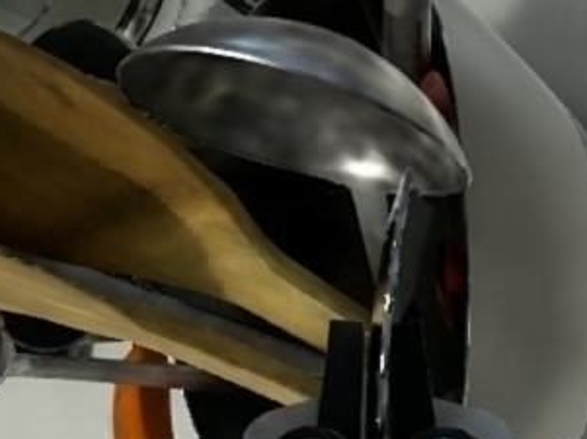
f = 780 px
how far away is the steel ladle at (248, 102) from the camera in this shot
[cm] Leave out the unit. 17.2
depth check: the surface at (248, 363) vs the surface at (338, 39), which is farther surface at (248, 363)
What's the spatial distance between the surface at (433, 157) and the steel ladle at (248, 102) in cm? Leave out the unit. 4.2
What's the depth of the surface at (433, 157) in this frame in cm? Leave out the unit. 15.8
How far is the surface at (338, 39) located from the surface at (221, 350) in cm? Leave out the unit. 11.1
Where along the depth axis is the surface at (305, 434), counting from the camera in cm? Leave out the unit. 11.6
